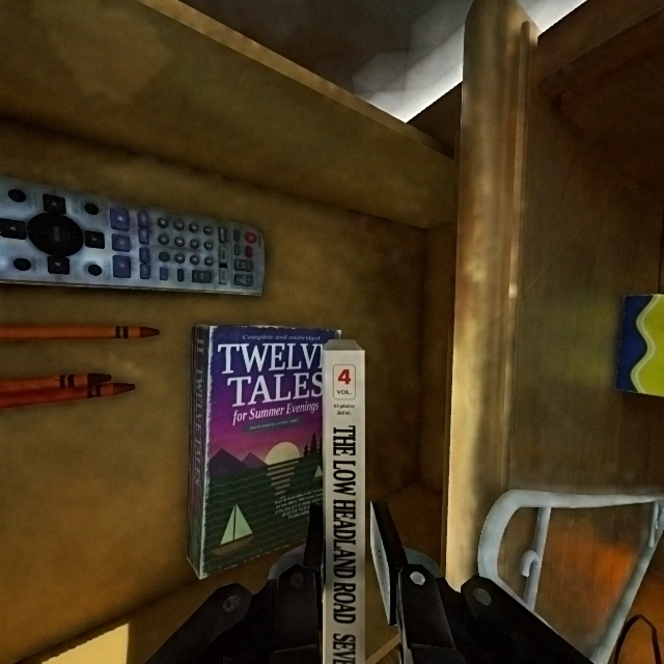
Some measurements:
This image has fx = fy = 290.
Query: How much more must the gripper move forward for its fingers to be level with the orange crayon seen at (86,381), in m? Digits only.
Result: 0.037
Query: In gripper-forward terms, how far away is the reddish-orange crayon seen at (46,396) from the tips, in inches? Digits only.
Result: 1.1
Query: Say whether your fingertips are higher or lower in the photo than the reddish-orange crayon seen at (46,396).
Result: lower
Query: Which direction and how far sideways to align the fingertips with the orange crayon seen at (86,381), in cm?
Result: 15.2 to the left
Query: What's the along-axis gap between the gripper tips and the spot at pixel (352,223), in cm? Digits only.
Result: 14.8
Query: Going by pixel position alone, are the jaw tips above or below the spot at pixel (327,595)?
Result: above
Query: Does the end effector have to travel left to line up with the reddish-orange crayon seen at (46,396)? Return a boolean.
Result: true
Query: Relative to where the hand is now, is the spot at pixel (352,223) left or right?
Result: right
